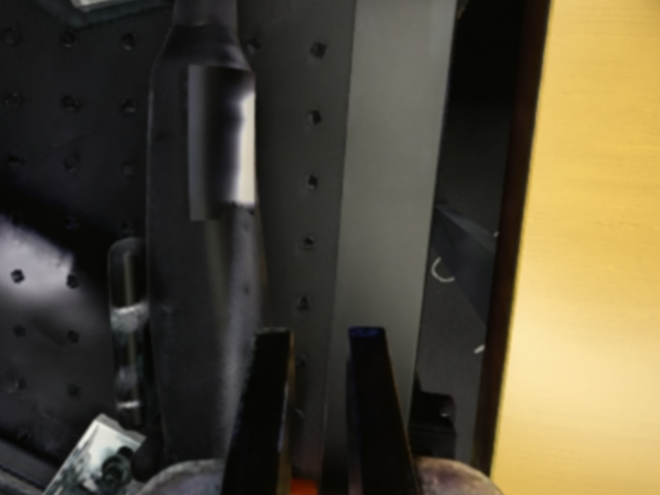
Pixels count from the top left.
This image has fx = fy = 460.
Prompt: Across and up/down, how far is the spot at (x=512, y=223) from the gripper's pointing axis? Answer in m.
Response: 0.087 to the right, 0.028 down

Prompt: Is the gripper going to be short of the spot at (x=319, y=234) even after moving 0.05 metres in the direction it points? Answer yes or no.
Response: yes

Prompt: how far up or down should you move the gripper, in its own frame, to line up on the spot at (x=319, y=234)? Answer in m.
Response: 0.021 down

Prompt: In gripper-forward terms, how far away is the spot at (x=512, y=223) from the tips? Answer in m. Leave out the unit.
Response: 0.121

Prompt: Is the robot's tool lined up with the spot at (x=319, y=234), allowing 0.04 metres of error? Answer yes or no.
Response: yes

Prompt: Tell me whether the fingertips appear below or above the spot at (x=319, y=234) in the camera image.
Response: below

